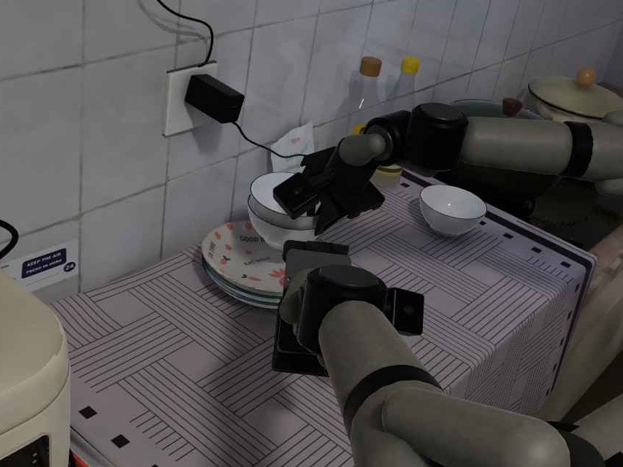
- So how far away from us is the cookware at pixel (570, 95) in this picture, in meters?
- 1.86 m
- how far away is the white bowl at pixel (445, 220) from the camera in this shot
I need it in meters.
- 1.33 m
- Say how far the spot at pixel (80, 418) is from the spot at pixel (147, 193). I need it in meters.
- 0.34 m
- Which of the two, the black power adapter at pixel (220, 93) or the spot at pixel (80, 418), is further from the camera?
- the black power adapter at pixel (220, 93)
